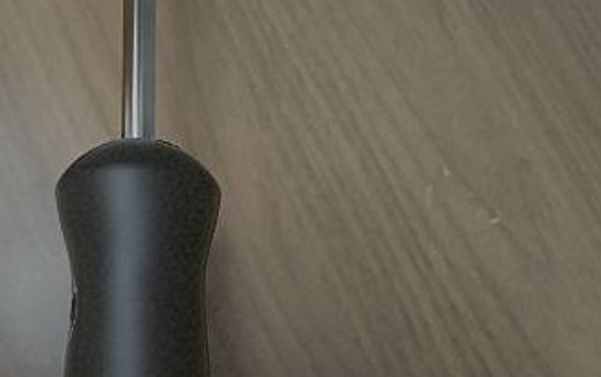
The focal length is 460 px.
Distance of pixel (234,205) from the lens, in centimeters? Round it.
16cm
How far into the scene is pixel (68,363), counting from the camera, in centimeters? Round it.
6cm
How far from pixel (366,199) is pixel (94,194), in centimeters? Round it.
12cm
